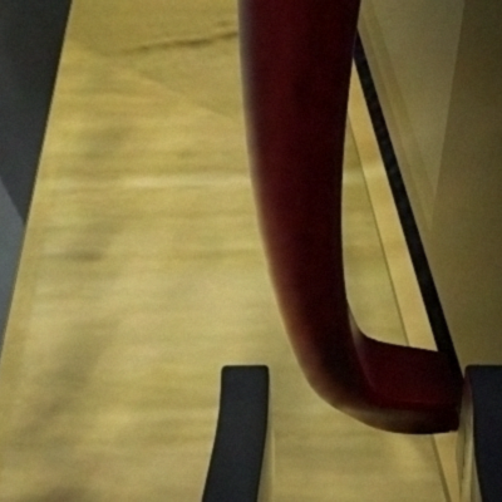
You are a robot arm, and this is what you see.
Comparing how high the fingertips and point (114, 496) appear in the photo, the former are higher.
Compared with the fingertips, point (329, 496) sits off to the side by 0.3 inches to the left.
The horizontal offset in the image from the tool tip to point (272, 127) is 0.5 inches to the left.
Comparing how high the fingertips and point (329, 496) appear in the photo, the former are higher.
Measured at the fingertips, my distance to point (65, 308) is 8.7 inches.
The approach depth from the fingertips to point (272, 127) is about 0.2 inches.
